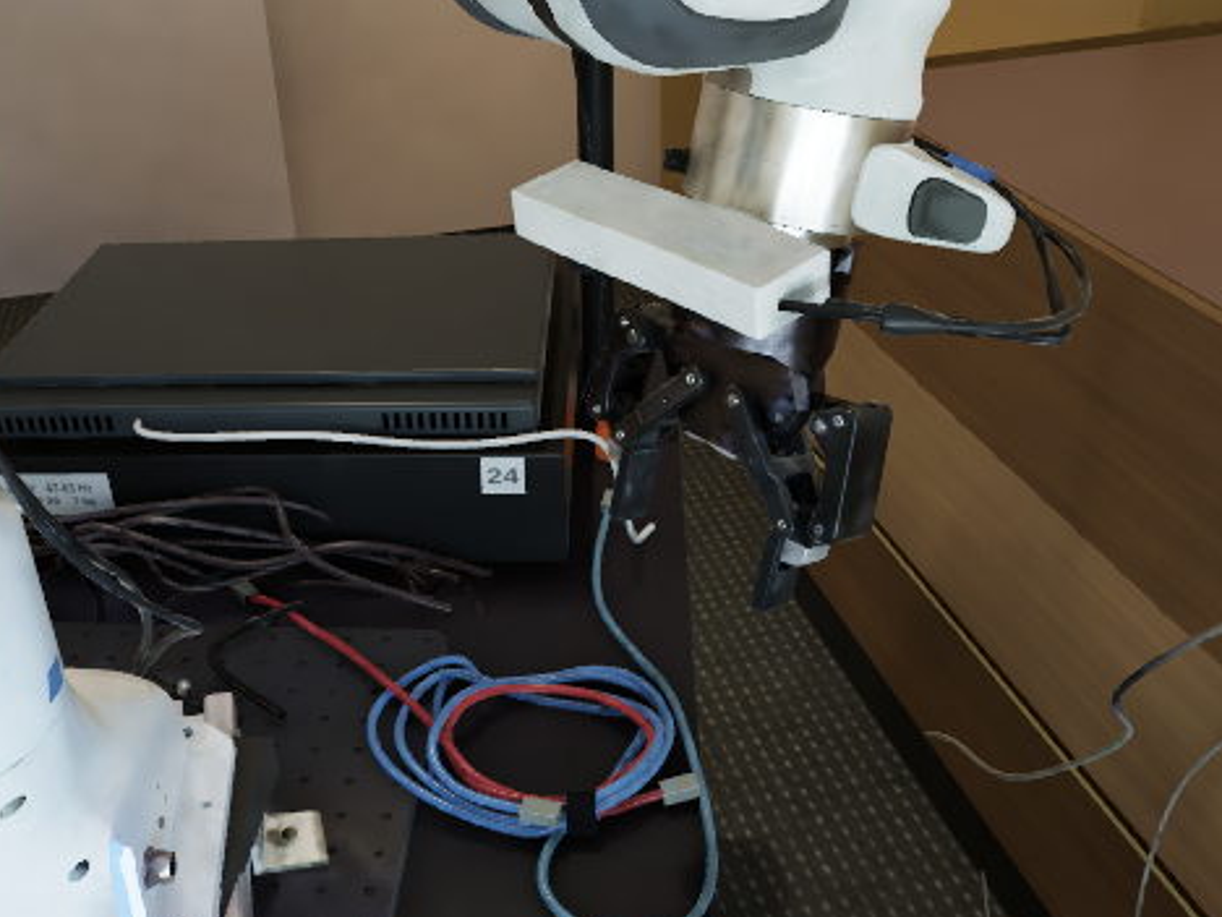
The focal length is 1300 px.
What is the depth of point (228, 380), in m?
0.90
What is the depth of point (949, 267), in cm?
139.8
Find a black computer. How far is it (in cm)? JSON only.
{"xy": [291, 353], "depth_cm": 91.9}
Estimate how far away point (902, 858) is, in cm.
157.5
